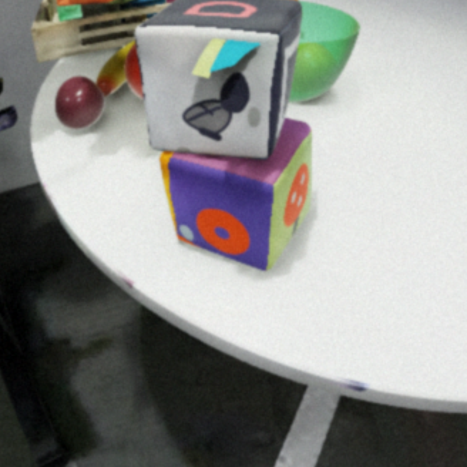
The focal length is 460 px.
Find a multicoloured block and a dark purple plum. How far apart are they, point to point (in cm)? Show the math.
Multicoloured block: at (248, 229), depth ≈ 28.4 cm
Dark purple plum: at (81, 113), depth ≈ 42.0 cm
Gap in the image plane ≈ 19.8 cm
Depth gap = 42.0 − 28.4 = 13.6 cm
Distance = √(gap in the image plane² + depth gap²) = √(19.8² + 13.6²) = 24.0 cm
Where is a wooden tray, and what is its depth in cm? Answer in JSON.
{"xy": [66, 39], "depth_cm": 58.1}
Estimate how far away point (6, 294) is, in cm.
117.5
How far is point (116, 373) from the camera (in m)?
1.014
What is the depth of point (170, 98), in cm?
24.9
